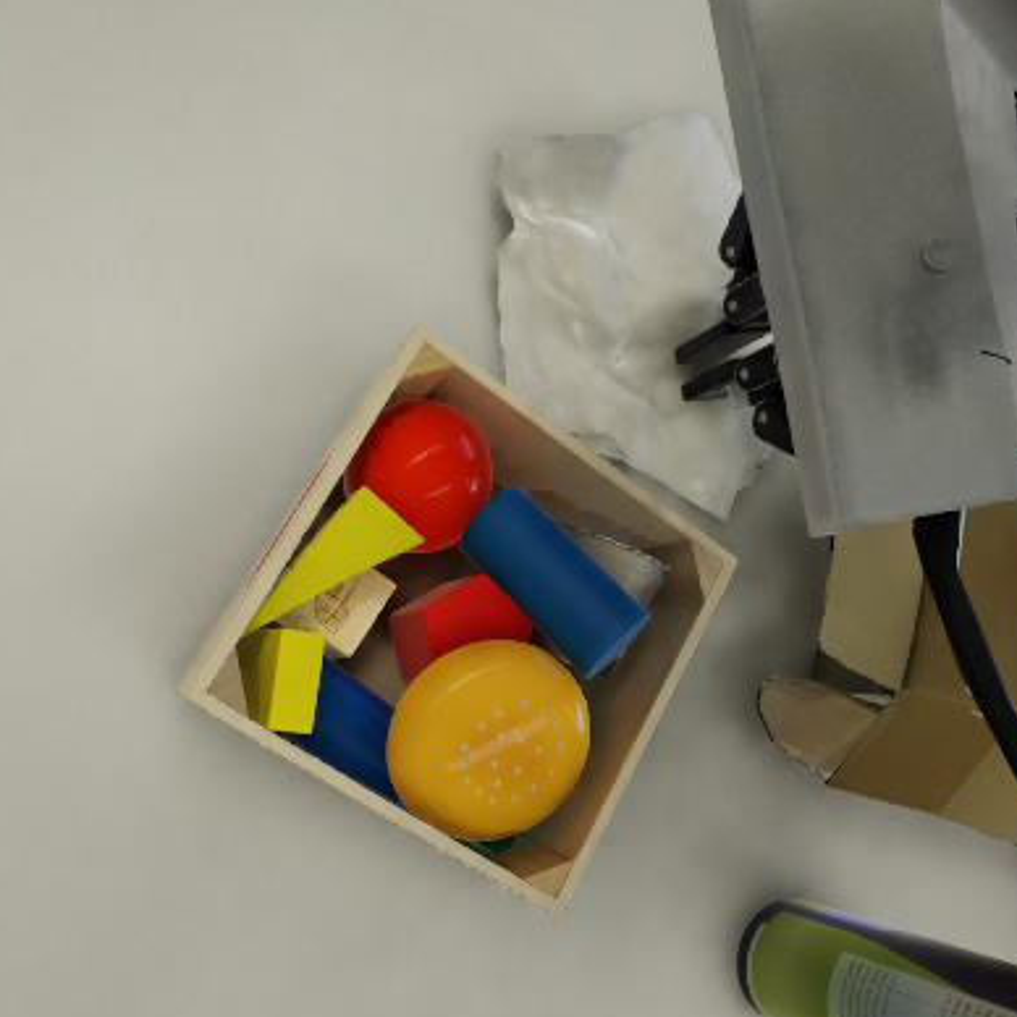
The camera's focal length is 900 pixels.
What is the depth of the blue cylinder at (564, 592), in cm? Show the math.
Actual size ≈ 6.3 cm
Edge pixels: (480, 508), (620, 649)
Apparent size = sqrt((620 - 480)^2 + (649 - 508)^2) = 199 px
Depth = focal length * actual size / apparent size = 900 * 6.3 / 199 = 28.5 cm
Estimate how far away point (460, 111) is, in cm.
34.9
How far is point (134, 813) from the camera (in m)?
0.298
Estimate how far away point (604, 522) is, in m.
0.322
